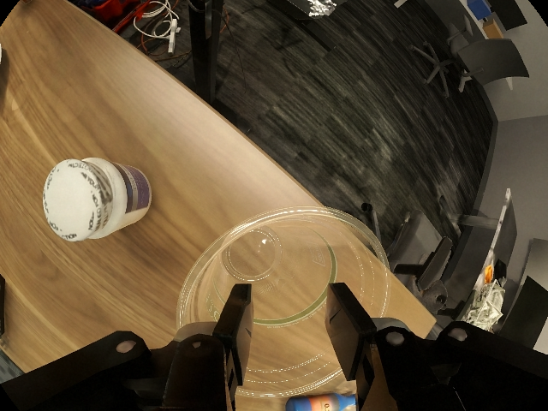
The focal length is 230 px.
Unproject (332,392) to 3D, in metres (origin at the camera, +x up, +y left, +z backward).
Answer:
(-0.257, -0.080, -0.227)

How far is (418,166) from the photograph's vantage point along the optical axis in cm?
161.1

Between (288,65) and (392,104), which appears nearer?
(288,65)

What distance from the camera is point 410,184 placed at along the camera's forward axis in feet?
5.228

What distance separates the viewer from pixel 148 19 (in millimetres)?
969

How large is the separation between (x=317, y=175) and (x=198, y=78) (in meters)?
0.875

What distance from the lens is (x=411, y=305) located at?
25.3 centimetres

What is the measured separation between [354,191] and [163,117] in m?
1.426

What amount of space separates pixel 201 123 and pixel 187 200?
2.48 inches

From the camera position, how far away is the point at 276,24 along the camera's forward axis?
1.205m

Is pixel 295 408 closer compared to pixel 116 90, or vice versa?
pixel 116 90

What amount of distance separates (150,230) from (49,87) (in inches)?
7.34

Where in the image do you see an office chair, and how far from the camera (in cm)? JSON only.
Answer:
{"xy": [408, 238], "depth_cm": 95.6}

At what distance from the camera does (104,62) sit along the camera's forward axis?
0.135m

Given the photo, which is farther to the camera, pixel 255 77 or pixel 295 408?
pixel 255 77

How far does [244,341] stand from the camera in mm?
61

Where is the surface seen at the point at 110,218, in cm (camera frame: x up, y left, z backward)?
(-0.7, 8.6, -9.7)

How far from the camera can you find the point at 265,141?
4.125ft
